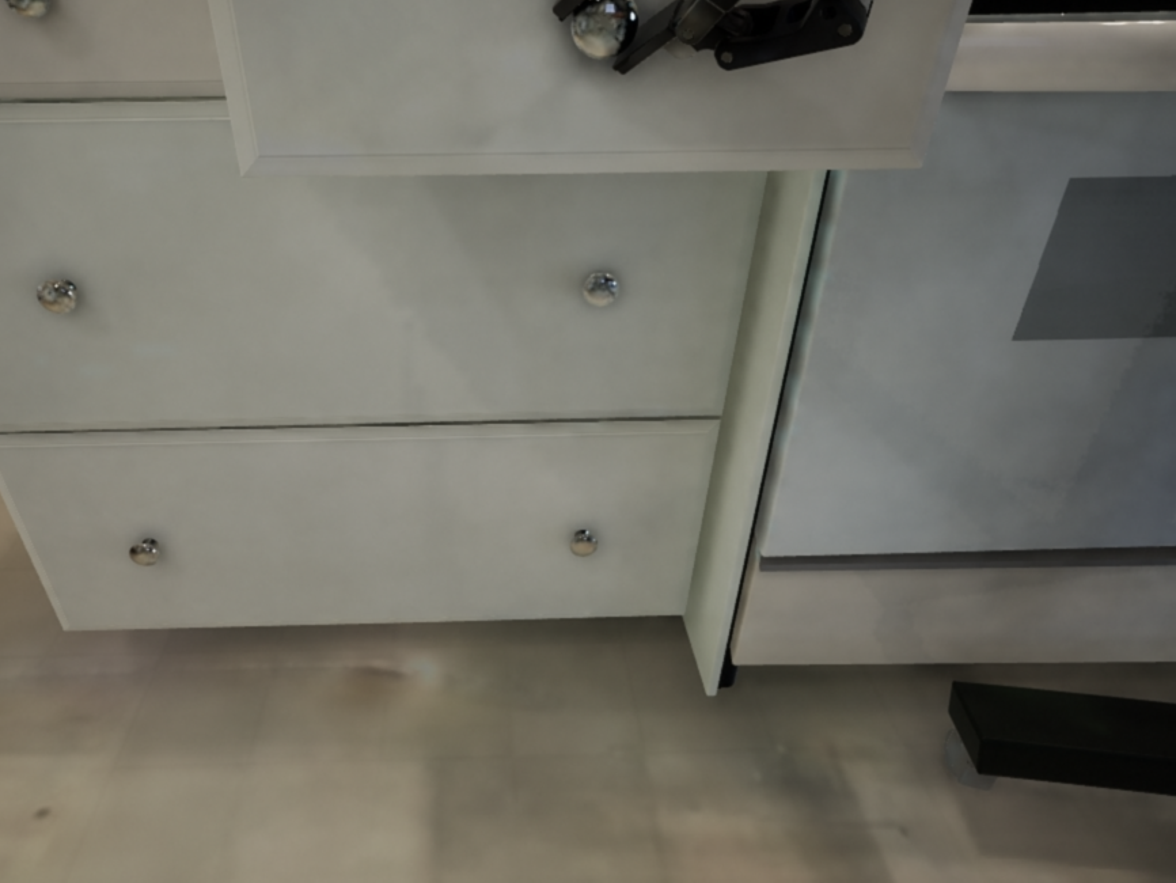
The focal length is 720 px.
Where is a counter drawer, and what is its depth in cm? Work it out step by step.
Location: (288, 503)
Edges: (19, 531), (703, 515)
Size in pixels = √((703 - 19)² + (531 - 515)²) = 684 px
Real size ≈ 73.9 cm
Depth = focal length · real size / size in pixels = 720 · 73.9 / 684 = 77.8 cm
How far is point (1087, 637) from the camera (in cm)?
79.9
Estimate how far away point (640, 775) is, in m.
0.808
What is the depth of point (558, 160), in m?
0.383
